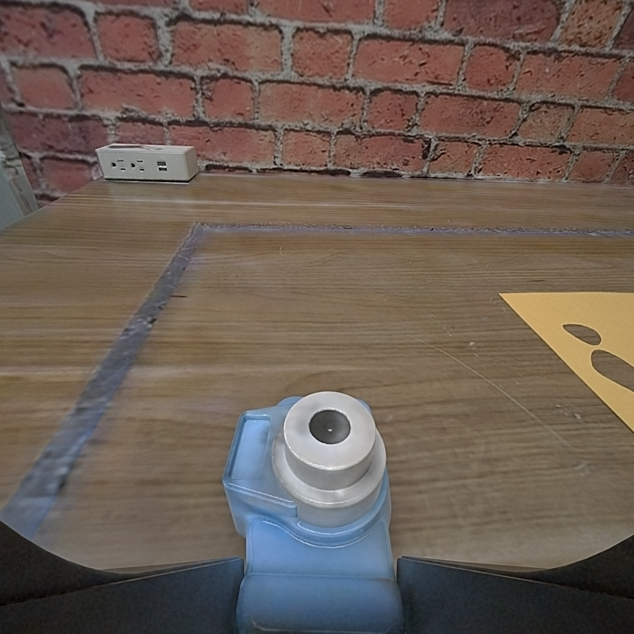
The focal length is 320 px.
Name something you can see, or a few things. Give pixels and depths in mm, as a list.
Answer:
- white box (137, 160): 524 mm

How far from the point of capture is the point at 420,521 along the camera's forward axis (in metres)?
0.143

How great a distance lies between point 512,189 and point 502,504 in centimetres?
64.1

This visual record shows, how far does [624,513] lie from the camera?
0.150m

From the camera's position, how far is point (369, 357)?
226 mm

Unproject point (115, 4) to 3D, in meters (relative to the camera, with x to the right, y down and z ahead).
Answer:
(-0.303, -0.468, 0.484)

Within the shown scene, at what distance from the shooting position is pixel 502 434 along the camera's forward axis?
18.1 centimetres

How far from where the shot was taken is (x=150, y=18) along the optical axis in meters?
0.494

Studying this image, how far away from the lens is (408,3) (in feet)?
1.645

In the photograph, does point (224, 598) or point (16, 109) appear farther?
point (16, 109)

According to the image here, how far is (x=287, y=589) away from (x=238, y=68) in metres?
0.674

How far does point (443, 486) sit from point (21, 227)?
49.5 centimetres

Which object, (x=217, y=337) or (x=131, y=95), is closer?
(x=217, y=337)

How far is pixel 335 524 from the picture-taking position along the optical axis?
92 mm

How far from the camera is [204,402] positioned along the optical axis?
189mm

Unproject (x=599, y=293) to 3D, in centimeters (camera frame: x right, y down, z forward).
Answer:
(27.1, -2.2, 30.9)

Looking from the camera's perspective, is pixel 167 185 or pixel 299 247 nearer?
pixel 299 247

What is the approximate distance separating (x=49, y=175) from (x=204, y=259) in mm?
524
